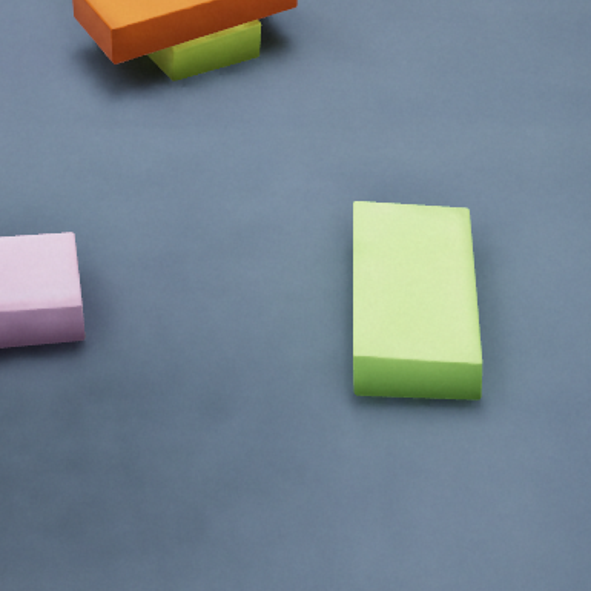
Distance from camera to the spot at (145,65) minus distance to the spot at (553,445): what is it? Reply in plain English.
Looks like 122mm.
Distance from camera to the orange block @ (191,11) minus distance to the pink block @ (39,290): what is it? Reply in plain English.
Looks like 84mm.
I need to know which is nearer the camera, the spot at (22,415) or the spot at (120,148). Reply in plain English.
Pretty sure it's the spot at (22,415).
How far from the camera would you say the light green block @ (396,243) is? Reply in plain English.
Approximately 454mm.
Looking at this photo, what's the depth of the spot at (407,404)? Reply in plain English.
427mm.
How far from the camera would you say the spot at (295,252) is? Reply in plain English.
That's 471mm.
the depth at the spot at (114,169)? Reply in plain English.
I'd estimate 497mm.
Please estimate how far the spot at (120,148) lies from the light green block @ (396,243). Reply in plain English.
Looks like 95mm.
